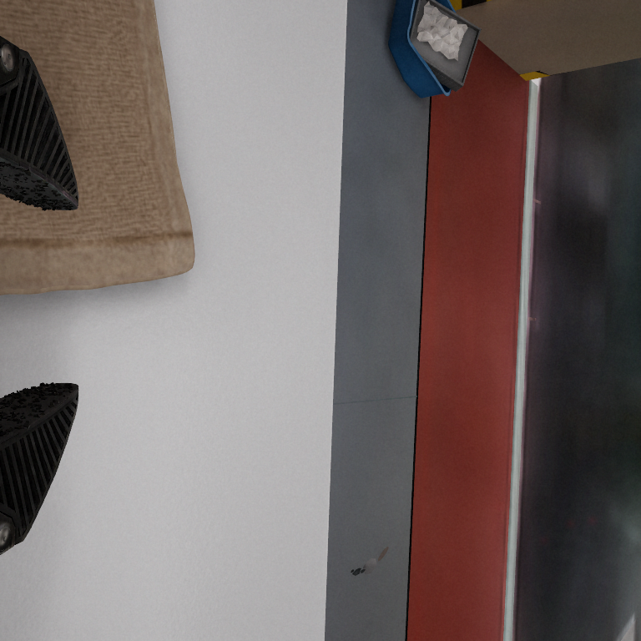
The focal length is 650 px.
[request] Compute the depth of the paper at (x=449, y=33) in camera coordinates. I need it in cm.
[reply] About 189.1 cm from the camera.
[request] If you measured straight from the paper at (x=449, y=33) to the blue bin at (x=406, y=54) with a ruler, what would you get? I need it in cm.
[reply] They're about 16.2 cm apart.
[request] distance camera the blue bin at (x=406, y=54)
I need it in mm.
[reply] Its depth is about 1843 mm.
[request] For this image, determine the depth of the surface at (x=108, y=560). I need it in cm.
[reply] Roughly 26.9 cm.
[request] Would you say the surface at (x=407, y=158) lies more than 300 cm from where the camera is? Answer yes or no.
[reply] No
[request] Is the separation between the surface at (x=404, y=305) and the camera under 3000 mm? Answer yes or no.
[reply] Yes
